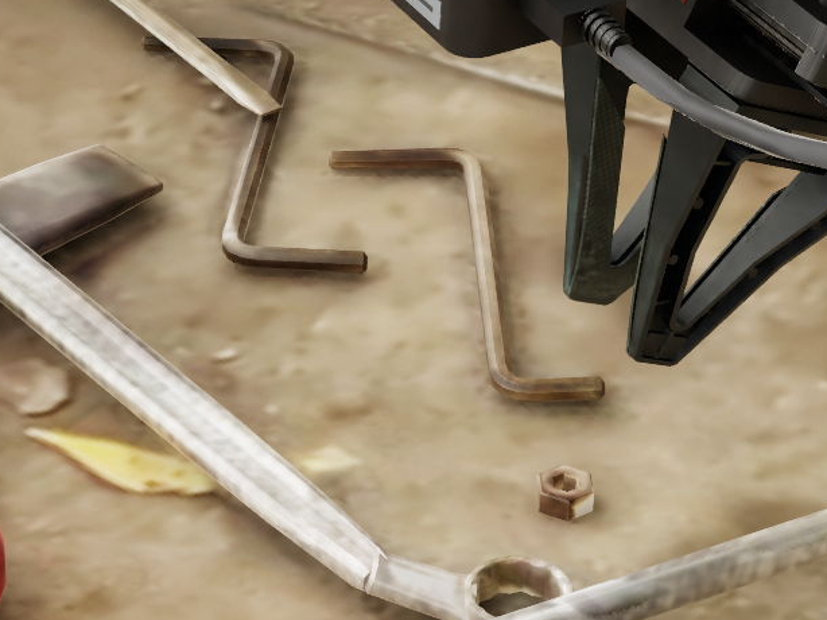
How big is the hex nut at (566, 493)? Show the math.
Physical size ≈ 1.4 cm
Endpoints: (536, 493), (593, 493)
Size in the image = 593 − 536 = 57 px
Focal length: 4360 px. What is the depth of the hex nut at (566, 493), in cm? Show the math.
Distance from the camera = focal length × physical size / size in the image = 4360 × 1.4 / 57 = 107.1 cm
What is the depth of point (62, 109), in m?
1.176
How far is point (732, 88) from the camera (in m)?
0.967
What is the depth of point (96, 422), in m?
1.065
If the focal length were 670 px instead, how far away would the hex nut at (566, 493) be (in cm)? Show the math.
Distance from the camera = focal length × physical size / size in the image = 670 × 1.4 / 57 = 16.5 cm
